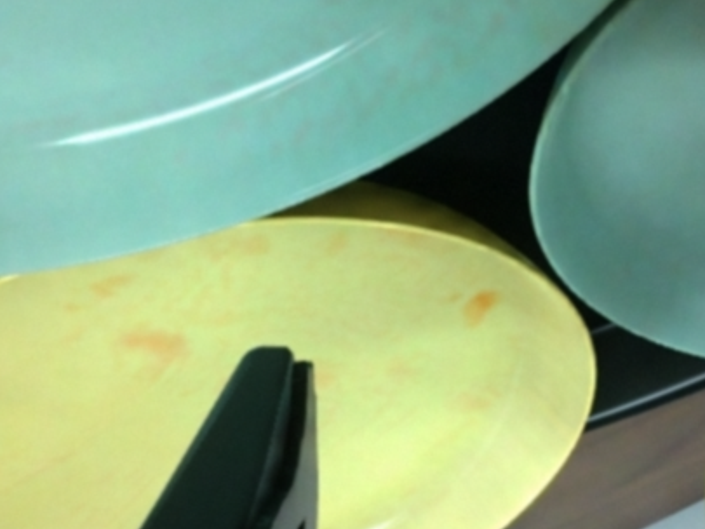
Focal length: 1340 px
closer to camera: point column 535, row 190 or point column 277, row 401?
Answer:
point column 277, row 401
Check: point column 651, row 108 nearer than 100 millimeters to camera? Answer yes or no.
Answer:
no
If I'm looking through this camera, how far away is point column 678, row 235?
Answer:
286 millimeters
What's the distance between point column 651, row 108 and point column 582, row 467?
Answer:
250 millimeters
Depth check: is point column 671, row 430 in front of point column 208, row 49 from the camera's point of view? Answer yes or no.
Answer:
no
